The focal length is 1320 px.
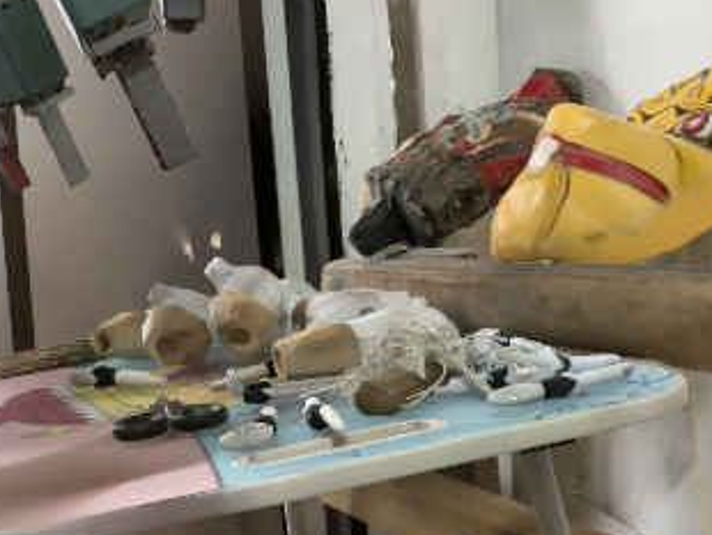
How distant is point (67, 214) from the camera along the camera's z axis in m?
1.622

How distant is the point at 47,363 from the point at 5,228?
28.99 inches

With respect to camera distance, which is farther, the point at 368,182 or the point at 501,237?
the point at 368,182

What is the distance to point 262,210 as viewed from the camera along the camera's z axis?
4.193 ft

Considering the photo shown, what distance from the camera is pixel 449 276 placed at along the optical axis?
0.952m

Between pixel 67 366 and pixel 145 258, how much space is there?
459mm

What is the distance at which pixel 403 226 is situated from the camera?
3.605ft

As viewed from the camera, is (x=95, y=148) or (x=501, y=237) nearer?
(x=501, y=237)

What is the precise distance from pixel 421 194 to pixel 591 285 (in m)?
0.280

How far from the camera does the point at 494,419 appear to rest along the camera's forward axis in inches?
25.40

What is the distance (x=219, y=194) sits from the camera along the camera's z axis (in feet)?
4.350

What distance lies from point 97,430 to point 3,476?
0.330 feet

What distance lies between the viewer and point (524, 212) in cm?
87.7

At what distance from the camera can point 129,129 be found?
146.7cm

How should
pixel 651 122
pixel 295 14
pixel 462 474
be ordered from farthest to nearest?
pixel 295 14, pixel 462 474, pixel 651 122

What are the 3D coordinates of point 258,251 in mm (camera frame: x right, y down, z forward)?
(-94, -16, 1279)

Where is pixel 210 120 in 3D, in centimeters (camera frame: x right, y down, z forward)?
(-14.7, -14.9, 132.6)
